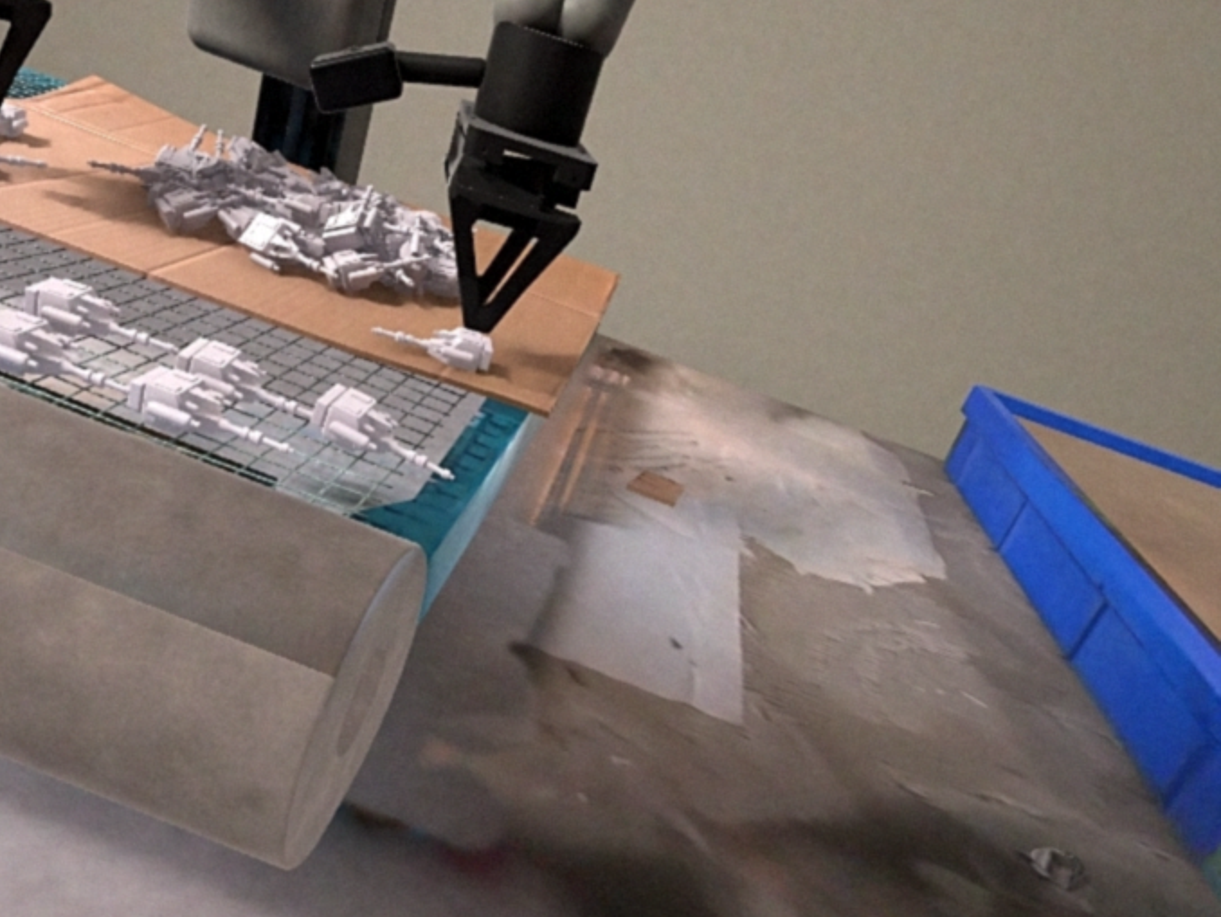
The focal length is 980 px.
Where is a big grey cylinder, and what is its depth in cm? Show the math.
Location: (209, 588)
Edges: (18, 763), (142, 439)
Apparent span = sqrt((142 - 18)**2 + (763 - 439)**2) = 347 px
Real span ~ 9.3 cm
Depth = focal length * real span / apparent span = 980 * 9.3 / 347 = 26.3 cm
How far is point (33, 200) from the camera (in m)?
0.58
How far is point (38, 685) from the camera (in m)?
0.24
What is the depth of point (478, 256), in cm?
79.9
